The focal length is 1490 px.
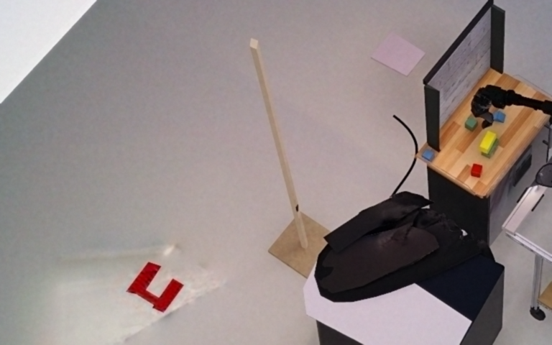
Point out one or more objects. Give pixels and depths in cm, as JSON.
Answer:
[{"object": "black jacket", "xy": [395, 235], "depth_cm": 444.0}]

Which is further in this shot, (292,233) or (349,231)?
(292,233)

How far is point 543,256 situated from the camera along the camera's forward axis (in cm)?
438.1

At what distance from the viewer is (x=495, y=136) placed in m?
4.502

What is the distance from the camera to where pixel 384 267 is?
440.9 centimetres

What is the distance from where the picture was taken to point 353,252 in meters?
4.452

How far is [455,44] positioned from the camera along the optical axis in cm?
427.7

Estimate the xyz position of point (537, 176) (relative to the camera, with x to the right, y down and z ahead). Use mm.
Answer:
(782, 12, 4464)

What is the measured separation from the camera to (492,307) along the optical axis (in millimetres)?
4517

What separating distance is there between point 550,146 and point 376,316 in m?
0.837

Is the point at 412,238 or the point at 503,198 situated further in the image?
the point at 503,198

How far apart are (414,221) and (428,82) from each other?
45.9 centimetres

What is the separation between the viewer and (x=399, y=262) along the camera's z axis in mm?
4402

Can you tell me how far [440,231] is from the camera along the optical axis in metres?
4.432

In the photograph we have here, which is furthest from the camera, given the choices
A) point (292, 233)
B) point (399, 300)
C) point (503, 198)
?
point (292, 233)

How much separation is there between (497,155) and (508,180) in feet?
0.527

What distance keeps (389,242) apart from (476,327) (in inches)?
14.20

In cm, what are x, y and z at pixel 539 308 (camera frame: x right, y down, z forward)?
(84.7, 43.8, 480.5)
